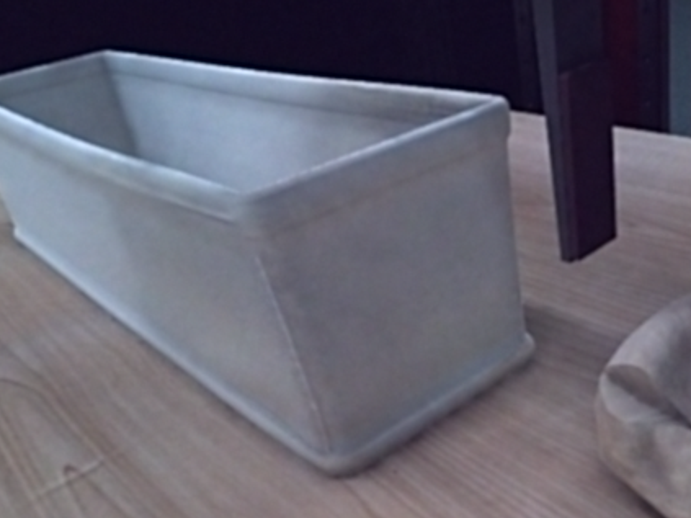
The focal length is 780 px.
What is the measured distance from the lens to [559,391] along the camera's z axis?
27.9cm

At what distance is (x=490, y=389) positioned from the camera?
0.290m

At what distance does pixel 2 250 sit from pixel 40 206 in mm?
112

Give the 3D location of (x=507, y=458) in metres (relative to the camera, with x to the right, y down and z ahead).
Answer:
(0.054, 0.067, 0.252)

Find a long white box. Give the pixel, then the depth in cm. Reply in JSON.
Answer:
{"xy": [195, 185], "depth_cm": 24.3}

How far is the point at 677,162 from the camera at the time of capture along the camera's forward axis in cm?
46.3

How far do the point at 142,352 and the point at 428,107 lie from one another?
0.590 ft

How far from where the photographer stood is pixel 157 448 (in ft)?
0.995

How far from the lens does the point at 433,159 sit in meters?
0.252

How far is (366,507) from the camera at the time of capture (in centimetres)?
24.6

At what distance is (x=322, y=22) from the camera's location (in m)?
1.985

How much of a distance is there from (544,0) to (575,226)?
0.201ft

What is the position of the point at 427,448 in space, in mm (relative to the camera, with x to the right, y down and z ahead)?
(29, 66, 266)

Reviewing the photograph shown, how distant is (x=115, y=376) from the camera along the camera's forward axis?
1.192 feet
